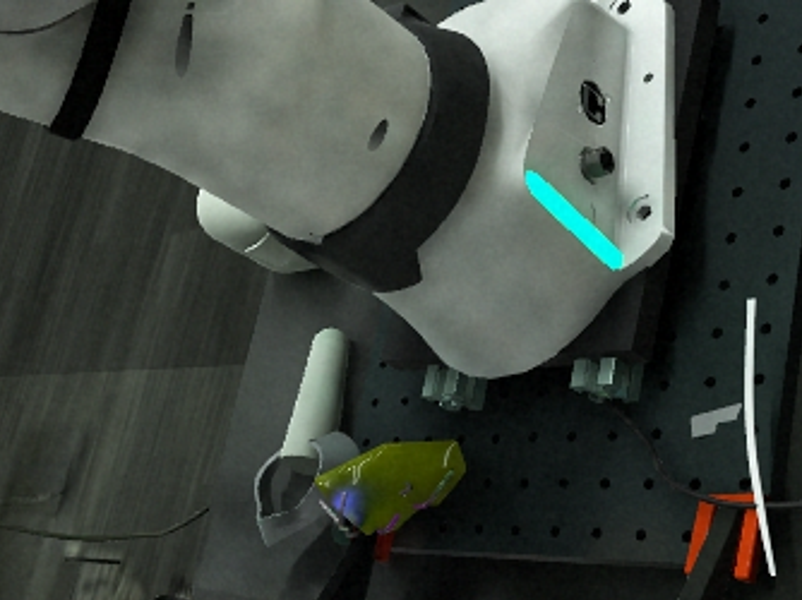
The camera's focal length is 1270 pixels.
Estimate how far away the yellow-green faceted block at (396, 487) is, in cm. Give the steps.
Physical size ≈ 4.3 cm
Endpoints: (377, 448), (410, 515)
Apparent size = √((410 − 377)² + (515 − 448)²) = 75 px
Distance = focal length × physical size ÷ apparent size = 1270 × 4.3 ÷ 75 = 72.8 cm
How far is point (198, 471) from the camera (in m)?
2.315
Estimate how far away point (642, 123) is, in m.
0.639
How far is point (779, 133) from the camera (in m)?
0.629
